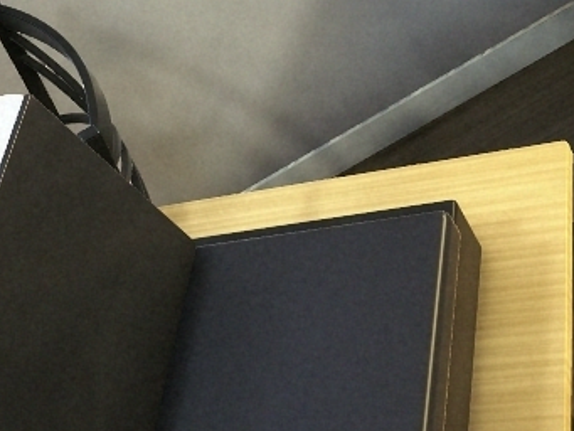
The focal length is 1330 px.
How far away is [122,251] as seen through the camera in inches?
43.55

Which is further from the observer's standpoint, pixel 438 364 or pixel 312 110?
pixel 312 110

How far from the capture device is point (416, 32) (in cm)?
254.9

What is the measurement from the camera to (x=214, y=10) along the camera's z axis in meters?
2.38

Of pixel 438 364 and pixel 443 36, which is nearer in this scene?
pixel 438 364

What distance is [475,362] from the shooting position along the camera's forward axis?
3.736ft

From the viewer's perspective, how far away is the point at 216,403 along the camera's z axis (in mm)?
1077

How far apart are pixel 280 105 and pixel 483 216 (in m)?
1.36

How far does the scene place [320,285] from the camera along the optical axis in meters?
1.11

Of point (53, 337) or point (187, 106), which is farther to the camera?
point (187, 106)

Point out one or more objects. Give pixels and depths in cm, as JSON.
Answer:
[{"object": "black rectangular panels", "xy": [79, 324], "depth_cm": 104.2}]

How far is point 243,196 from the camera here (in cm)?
138.0

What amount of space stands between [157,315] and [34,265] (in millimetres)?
145

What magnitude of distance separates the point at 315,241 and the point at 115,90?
1354mm

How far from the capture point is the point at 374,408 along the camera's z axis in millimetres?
1010

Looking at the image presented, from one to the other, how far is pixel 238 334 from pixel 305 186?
27.8cm

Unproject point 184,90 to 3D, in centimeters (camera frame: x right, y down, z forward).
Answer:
(-19.1, -23.3, 247.2)

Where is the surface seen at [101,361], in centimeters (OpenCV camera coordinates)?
(-14.7, 11.5, 105.3)
